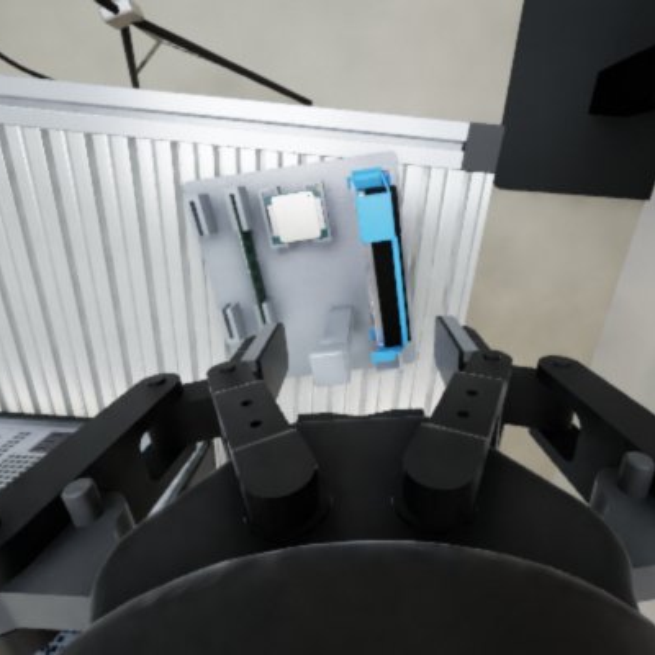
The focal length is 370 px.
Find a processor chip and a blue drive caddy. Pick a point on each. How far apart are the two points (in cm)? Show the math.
Processor chip: at (298, 220), depth ≈ 34.7 cm
Blue drive caddy: at (382, 239), depth ≈ 22.0 cm
Difference across the image ≈ 8.9 cm
Depth difference = 34.7 - 22.0 = 12.7 cm
Straight-line distance = sqrt(difference across the image^2 + depth difference^2) = sqrt(8.9^2 + 12.7^2) = 15.5 cm
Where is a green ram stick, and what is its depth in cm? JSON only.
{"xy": [252, 262], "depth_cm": 36.2}
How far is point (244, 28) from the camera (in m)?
0.979
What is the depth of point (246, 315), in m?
0.401
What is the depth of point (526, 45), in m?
0.974
